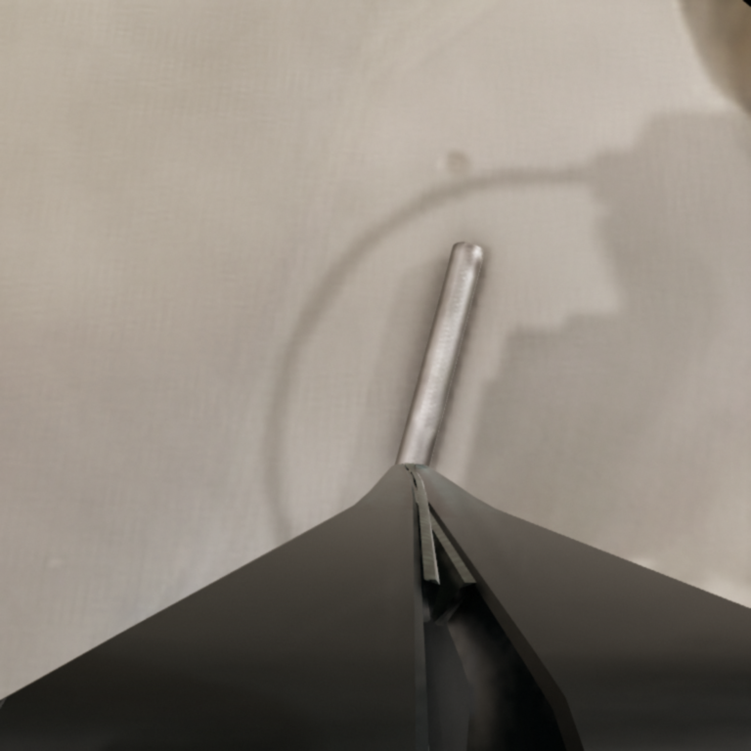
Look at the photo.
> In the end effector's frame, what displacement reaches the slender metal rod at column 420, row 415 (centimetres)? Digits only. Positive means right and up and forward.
0.9, -1.8, 7.5
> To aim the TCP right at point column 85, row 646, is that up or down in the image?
down
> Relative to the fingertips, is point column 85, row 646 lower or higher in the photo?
Lower
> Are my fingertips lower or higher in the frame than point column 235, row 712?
Higher
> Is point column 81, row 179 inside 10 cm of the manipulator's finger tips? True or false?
False
